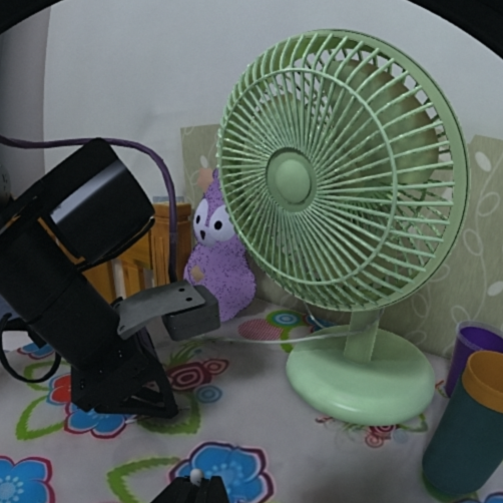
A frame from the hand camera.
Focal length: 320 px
1. Question for the scene: gripper goes 3 centimeters ahead in its facing direction — is the dark teal cup at (477, 433) still beyond it? (yes/no)
Yes
2. Is the gripper more to the left than the dark teal cup at (477, 433) is? (yes/no)
Yes
3. Figure out whether the green desk fan at (265, 162) lies left or right of the hand.
Right
